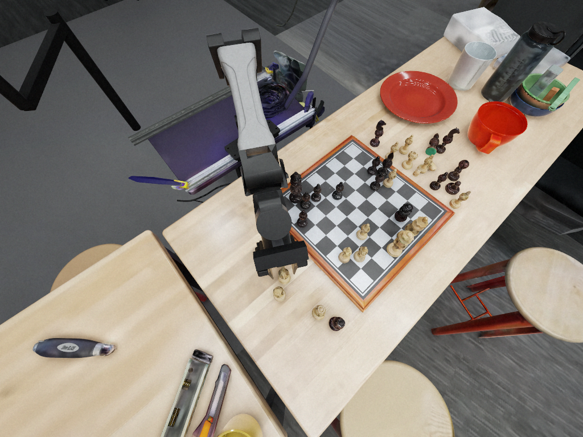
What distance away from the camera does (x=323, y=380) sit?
53.5 centimetres

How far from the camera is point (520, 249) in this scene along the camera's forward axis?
1683 millimetres

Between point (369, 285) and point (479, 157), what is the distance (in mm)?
554

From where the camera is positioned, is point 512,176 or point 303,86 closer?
point 512,176

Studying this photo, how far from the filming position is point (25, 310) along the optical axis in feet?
1.965

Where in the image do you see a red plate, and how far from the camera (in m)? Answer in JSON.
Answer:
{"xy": [436, 104], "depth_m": 0.876}

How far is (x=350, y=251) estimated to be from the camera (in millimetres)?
581

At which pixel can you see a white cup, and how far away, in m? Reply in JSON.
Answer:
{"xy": [472, 57], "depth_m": 0.808}

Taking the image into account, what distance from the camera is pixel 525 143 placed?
804 millimetres

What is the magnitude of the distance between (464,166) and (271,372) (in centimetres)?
74.0

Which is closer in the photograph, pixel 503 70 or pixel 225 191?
pixel 225 191

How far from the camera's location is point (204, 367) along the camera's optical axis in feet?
1.744

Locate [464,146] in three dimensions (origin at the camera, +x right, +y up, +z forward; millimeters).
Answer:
(547, 227, 801)

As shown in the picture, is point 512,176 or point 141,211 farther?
point 141,211

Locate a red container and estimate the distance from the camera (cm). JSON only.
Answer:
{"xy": [502, 119], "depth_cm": 79.9}

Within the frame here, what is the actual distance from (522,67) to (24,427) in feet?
5.005

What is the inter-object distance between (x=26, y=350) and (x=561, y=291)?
159.5 cm

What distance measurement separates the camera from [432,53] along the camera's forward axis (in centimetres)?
100.1

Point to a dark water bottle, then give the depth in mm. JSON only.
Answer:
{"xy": [505, 73], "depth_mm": 802}

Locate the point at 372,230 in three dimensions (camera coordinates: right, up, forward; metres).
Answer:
(0.209, -0.032, 0.659)

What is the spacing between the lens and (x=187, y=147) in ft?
3.021
